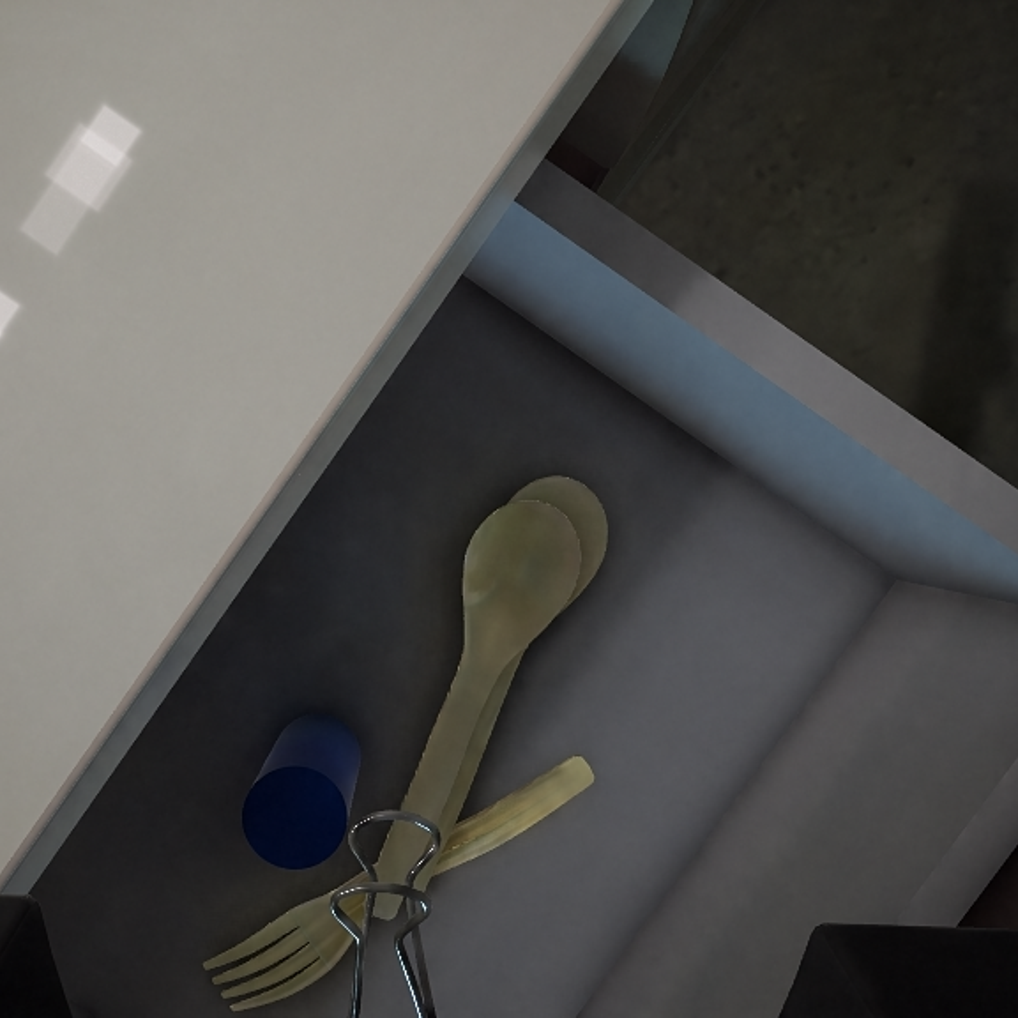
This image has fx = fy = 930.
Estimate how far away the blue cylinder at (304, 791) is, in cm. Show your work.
Actual span ≈ 2.8 cm
Edge pixels: (261, 770), (349, 814)
Span in the image = √((349 − 261)² + (814 − 770)²) = 98 px
Depth = focal length × actual span / span in the image = 930 × 2.8 / 98 = 26.6 cm
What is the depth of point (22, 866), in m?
0.152
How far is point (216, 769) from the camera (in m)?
0.320
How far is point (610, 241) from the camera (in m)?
0.214
